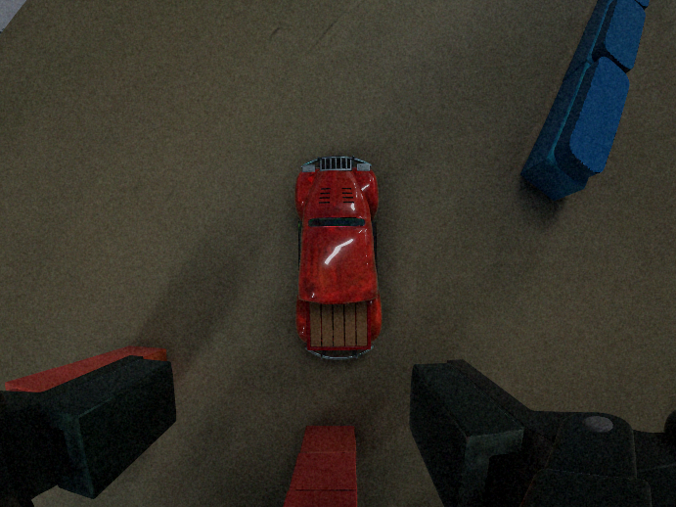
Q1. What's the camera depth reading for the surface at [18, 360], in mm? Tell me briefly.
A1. I'd say 224 millimeters.

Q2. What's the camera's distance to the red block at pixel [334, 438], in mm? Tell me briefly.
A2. 198 millimeters from the camera.

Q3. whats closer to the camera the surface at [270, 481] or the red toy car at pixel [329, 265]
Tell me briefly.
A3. That's the red toy car at pixel [329, 265].

